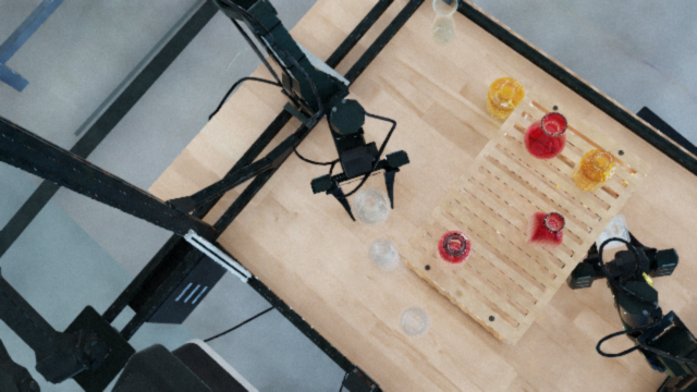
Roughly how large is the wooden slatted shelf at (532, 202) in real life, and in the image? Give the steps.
Real size ≈ 40.5 cm
Endpoints: (453, 303), (594, 126)
Size in pixels = √((594 - 453)² + (303 - 126)²) = 226 px
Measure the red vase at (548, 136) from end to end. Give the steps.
Real size ≈ 6.9 cm
Endpoints: (524, 136), (566, 136)
Size in pixels = 566 - 524 = 42 px
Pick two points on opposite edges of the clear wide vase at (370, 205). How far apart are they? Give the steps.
Real size ≈ 7.1 cm
Endpoints: (357, 220), (384, 192)
Size in pixels = √((384 - 357)² + (220 - 192)²) = 39 px
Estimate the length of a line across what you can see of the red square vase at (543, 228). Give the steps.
Real size ≈ 6.0 cm
Endpoints: (528, 227), (564, 231)
Size in pixels = √((564 - 528)² + (231 - 227)²) = 36 px
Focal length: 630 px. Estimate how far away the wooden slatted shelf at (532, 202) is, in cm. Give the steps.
Distance = focal length · real size / size in pixels = 630 · 40.5 / 226 = 112.9 cm
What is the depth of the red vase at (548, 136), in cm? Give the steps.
Distance = focal length · real size / size in pixels = 630 · 6.9 / 42 = 103.5 cm
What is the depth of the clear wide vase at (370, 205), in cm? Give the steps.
Distance = focal length · real size / size in pixels = 630 · 7.1 / 39 = 114.7 cm
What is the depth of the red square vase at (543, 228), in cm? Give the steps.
Distance = focal length · real size / size in pixels = 630 · 6.0 / 36 = 105.0 cm
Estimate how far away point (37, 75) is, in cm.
233.8
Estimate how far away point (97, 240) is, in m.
2.17
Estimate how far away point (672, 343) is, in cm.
100.1
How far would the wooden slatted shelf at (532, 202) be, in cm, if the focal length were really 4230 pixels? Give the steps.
Distance = focal length · real size / size in pixels = 4230 · 40.5 / 226 = 758.0 cm
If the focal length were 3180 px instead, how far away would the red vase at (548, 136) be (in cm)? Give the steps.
Distance = focal length · real size / size in pixels = 3180 · 6.9 / 42 = 522.4 cm
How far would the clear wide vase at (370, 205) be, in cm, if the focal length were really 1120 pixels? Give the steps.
Distance = focal length · real size / size in pixels = 1120 · 7.1 / 39 = 203.9 cm
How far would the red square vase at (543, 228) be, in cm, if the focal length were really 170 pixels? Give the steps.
Distance = focal length · real size / size in pixels = 170 · 6.0 / 36 = 28.3 cm
